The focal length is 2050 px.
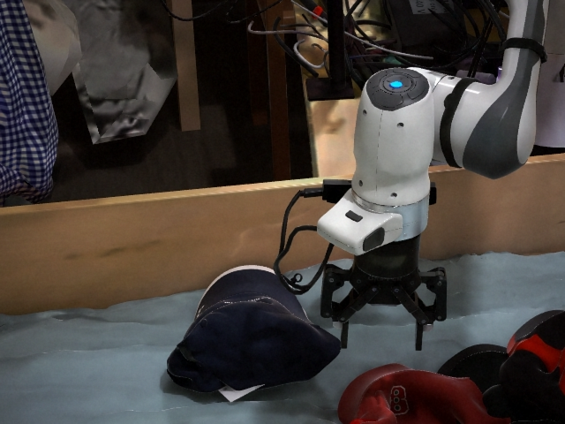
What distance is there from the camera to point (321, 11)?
335.6cm

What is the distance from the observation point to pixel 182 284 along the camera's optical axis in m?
2.709

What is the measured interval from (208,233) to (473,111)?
526mm

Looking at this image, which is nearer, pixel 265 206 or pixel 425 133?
pixel 425 133

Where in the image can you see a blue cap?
[219,349]

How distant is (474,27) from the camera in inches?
124.82

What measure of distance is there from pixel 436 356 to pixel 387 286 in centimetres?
27.7

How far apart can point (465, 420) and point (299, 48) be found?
1021 millimetres

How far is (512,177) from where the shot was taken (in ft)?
8.809

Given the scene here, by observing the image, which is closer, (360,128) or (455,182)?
(360,128)

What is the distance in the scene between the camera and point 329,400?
256.2 centimetres

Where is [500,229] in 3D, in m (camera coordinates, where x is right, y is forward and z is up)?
(0.290, 2.724, -0.023)

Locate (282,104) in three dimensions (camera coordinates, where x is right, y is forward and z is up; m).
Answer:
(-0.001, 4.285, 0.224)

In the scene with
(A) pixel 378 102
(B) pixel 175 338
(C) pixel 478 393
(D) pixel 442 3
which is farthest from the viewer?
(D) pixel 442 3

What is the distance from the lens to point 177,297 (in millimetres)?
2706

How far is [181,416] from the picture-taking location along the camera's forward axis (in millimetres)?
2506

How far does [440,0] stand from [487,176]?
1.006 metres

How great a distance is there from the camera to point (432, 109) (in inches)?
87.96
